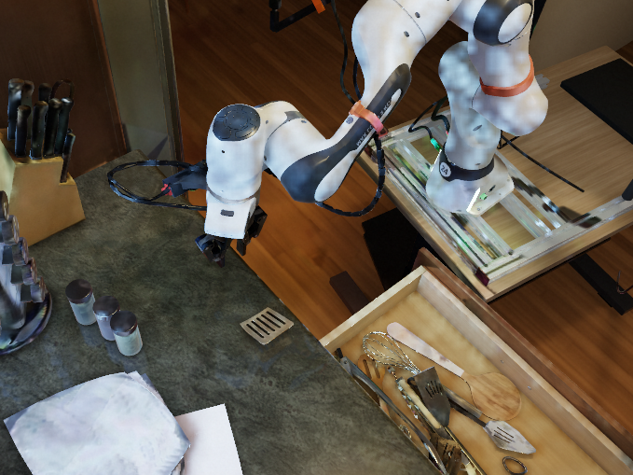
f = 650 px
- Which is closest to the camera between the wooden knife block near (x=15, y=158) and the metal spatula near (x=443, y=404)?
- The wooden knife block.
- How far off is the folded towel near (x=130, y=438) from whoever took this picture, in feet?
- 3.4 ft.
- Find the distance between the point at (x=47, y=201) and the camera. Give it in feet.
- 4.0 ft.
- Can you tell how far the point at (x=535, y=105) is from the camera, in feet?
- 4.2 ft.
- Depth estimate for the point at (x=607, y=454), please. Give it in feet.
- 4.1 ft.
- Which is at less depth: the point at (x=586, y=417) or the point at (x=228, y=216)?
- The point at (x=228, y=216).
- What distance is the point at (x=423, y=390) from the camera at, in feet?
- 4.3 ft.
